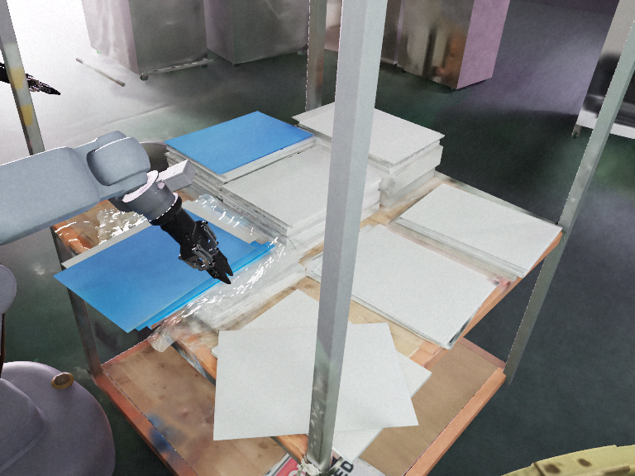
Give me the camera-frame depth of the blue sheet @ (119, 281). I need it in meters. 1.12
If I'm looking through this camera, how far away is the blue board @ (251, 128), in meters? 1.61
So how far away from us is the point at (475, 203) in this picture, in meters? 1.52
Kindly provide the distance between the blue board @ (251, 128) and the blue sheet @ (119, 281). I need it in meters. 0.69
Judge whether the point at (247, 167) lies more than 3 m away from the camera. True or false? False
